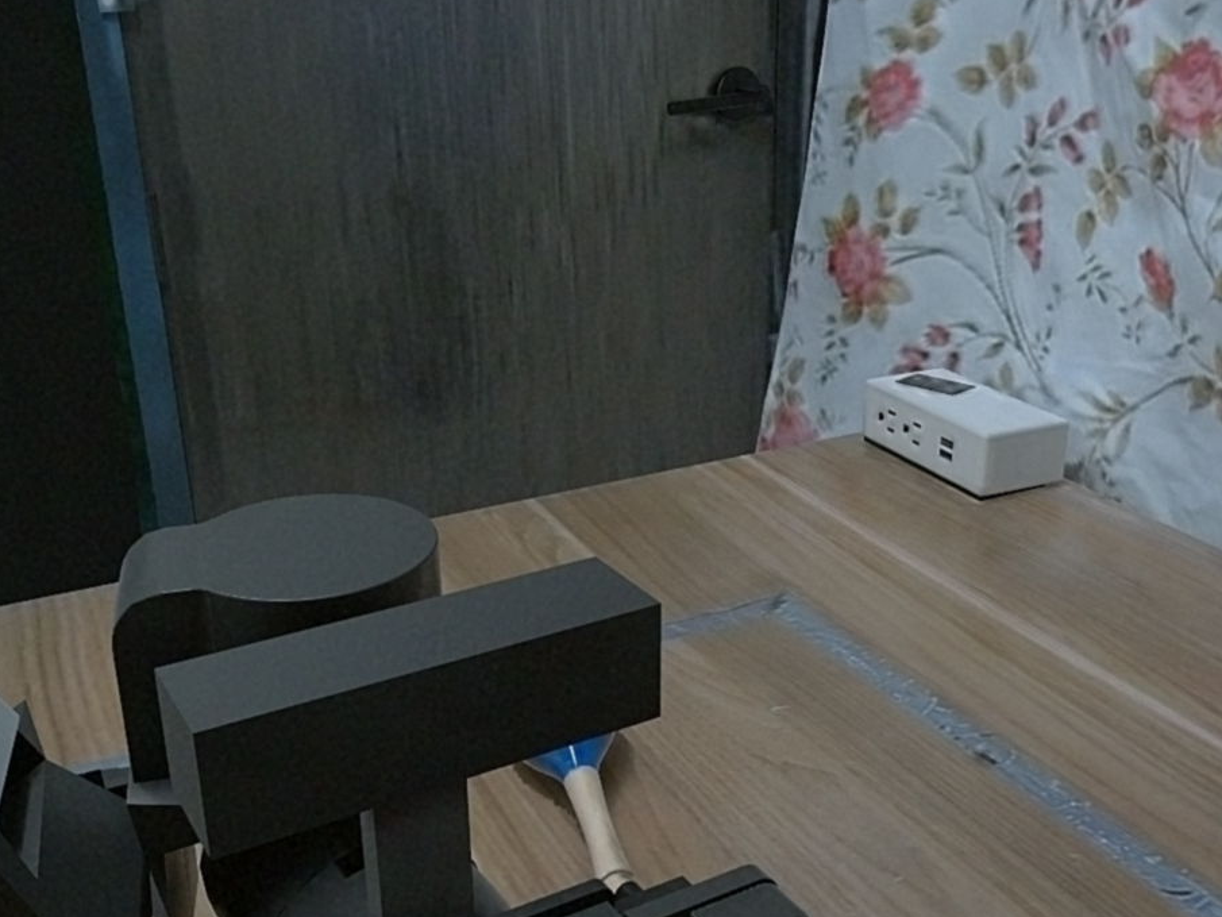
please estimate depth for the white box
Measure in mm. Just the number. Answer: 950
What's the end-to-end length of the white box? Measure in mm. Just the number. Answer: 155
